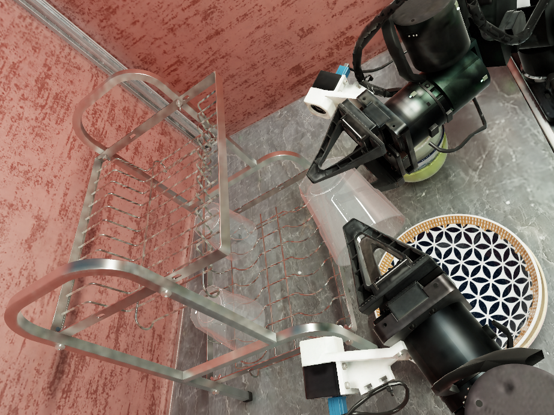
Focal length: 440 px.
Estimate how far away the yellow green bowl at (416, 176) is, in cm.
64.5
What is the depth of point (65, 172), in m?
0.810
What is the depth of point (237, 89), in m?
1.088
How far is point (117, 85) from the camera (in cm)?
103.2
